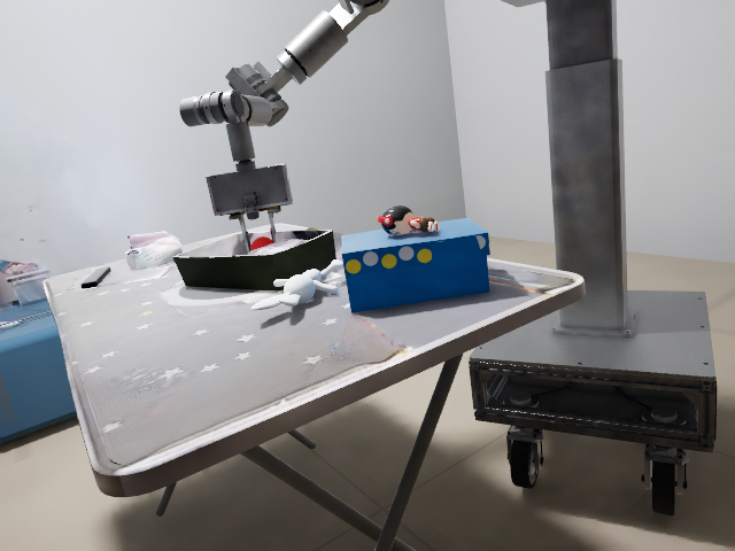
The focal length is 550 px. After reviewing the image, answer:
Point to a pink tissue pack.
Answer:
[155, 251]

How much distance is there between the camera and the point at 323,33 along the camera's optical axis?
1373 millimetres

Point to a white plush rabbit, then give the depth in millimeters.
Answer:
(309,280), 918 millimeters

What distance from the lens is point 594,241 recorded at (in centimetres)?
129.8

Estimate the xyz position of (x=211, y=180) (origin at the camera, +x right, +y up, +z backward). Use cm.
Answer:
(-32.2, 19.6, -113.4)

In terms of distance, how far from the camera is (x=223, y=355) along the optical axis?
75.2cm

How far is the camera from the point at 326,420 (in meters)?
1.981

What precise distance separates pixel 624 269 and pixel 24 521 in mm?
1868

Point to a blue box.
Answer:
(385, 282)

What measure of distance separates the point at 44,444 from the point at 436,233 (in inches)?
78.52

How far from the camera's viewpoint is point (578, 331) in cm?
136.5

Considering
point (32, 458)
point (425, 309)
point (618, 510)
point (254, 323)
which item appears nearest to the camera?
point (425, 309)

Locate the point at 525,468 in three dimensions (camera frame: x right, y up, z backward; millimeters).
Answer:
(401, -491, -1390)

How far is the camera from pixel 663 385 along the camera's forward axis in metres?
1.148

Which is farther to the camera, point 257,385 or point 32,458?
point 32,458

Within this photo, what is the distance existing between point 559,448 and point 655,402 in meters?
0.384

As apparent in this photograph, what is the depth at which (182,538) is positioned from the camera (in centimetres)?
149.1

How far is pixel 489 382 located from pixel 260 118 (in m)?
0.899

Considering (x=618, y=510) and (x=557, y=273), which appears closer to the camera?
(x=557, y=273)

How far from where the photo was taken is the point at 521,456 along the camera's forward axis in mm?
1400
